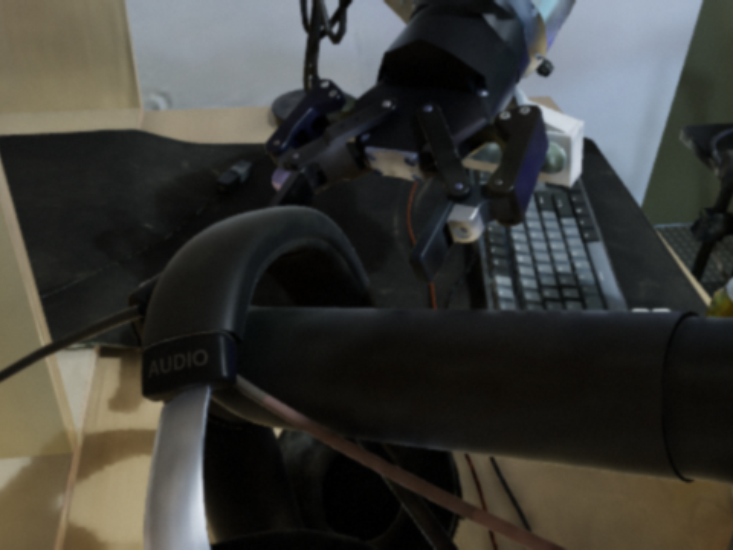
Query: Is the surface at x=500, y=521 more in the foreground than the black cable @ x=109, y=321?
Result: yes
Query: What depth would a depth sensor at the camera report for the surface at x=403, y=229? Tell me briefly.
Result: Estimated at 34.3 inches.
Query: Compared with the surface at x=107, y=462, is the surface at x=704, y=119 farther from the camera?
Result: yes
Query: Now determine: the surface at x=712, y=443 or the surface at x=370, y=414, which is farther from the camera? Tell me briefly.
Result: The surface at x=370, y=414 sits farther back.
